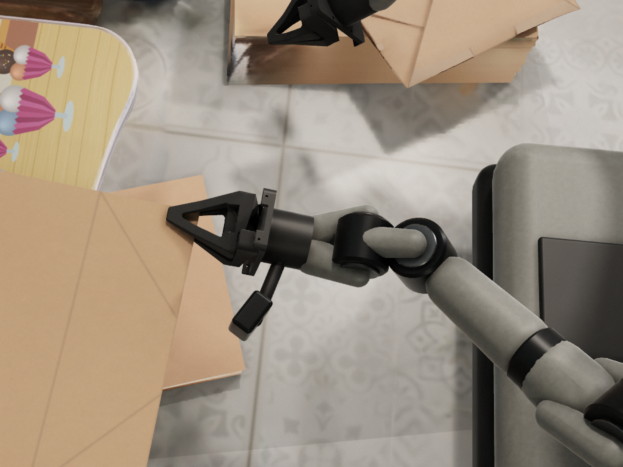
Operator: Looking at this photo, what's the depth of the point at x=492, y=260? [feet] Roughly is fine.
Robot: 5
Operator: Looking at this photo, what's the depth of the point at x=214, y=374? [feet] Roughly is fine.
Robot: 5
Operator: Looking at this photo, what's the depth of the point at x=31, y=245? [feet] Roughly is fine.
Robot: 4
Operator: Looking at this photo, what's the depth of the point at x=34, y=313? [feet] Roughly is fine.
Robot: 4
Operator: Looking at this photo, what's the depth of the point at x=546, y=303? [feet] Roughly is fine.
Robot: 4
Operator: Looking at this photo, what's the depth of the point at x=80, y=2? [feet] Roughly is fine.
Robot: 5
Operator: the point at x=53, y=214 further than 2 feet from cam
Reply YES or NO.
Robot: YES.
